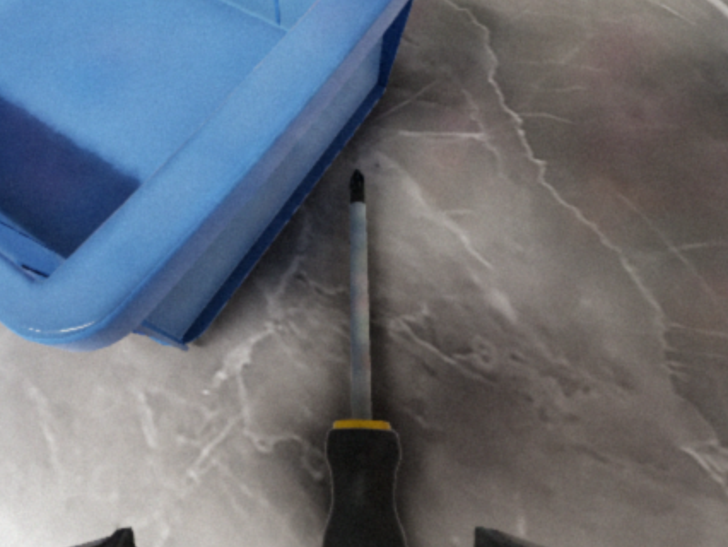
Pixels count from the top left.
<question>Which is closer to where the photo was taken from, the spot at 708,511 or the black screwdriver seen at 366,532?
[1] the spot at 708,511
[2] the black screwdriver seen at 366,532</question>
<answer>2</answer>
<question>What's the distance from my viewpoint to the spot at 327,41?
[1] 77 mm
[2] 18 mm
[3] 37 mm
[4] 160 mm</question>
<answer>1</answer>
<question>Please verify whether the lens is less than 89 mm from the spot at 204,65.
[1] No
[2] Yes</question>
<answer>1</answer>
<question>Does the spot at 328,223 sit beyond the 200 mm mark from the camera?
[1] No
[2] Yes</question>
<answer>1</answer>
<question>What's the distance from my viewpoint to the spot at 98,195?
[1] 228 mm
[2] 123 mm</question>
<answer>2</answer>
